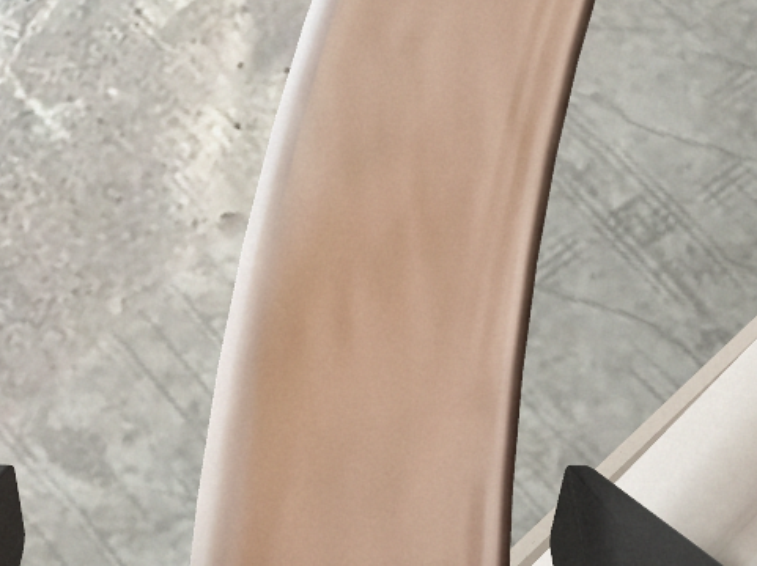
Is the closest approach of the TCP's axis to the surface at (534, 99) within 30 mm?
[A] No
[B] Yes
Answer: [A] No
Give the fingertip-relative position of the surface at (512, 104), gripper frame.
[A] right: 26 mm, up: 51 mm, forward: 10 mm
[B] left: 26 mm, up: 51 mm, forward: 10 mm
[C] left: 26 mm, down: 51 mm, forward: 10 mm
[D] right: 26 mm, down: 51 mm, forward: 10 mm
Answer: [A] right: 26 mm, up: 51 mm, forward: 10 mm
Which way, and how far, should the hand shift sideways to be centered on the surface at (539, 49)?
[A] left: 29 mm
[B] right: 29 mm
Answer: [B] right: 29 mm
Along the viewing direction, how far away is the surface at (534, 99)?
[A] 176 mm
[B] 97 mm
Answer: [B] 97 mm
